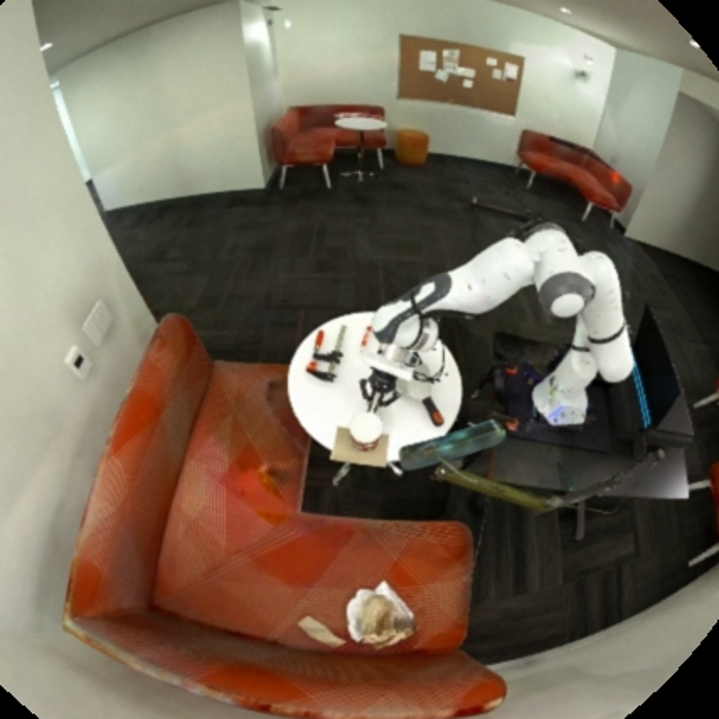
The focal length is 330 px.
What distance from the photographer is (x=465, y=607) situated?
0.898m

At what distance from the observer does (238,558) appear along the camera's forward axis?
0.954 m

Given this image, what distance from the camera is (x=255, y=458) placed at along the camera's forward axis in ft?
3.876

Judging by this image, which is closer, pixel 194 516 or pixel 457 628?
pixel 457 628

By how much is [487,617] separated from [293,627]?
989 mm

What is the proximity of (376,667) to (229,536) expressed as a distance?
2.244 feet

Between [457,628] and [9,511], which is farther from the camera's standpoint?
[457,628]

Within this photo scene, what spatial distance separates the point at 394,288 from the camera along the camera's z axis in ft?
8.022

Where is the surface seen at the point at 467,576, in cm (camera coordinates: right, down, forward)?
(40.4, 78.4, 96.4)

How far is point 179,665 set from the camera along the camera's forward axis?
1.589ft

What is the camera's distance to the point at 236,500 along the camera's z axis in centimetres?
107.9

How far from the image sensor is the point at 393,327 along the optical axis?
0.762 meters

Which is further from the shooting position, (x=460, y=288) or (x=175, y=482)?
(x=175, y=482)

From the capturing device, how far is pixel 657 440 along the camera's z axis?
2.649 ft

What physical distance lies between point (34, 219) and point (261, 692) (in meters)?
1.506

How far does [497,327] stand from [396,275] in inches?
35.02

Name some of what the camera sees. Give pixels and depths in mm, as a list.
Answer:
- crumpled paper (378, 613): 862 mm
- sofa (226, 455): 1177 mm
- brown paper sheet (349, 452): 952 mm

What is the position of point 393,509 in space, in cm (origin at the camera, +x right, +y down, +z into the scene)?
(17.9, 75.2, 152.5)
